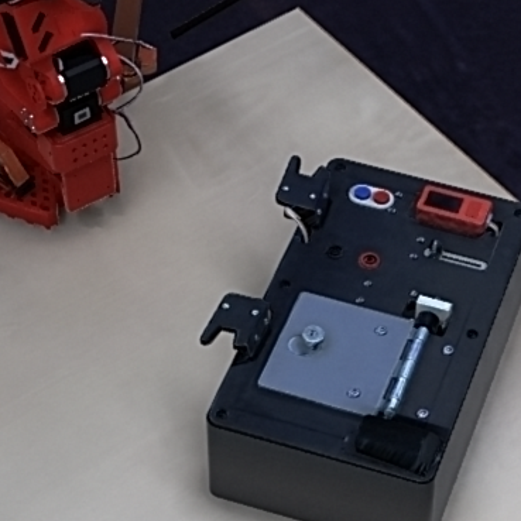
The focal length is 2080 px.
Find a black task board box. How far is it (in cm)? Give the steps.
Position in the image: (355, 292)
Endpoints: (217, 306), (491, 385)
Size in pixels = √((491 - 217)² + (385 - 306)²) = 285 px
Actual size ≈ 19.8 cm
Depth = focal length × actual size / size in pixels = 2080 × 19.8 / 285 = 144.5 cm
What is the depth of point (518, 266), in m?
1.446
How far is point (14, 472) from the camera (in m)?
1.397
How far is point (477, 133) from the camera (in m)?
2.670
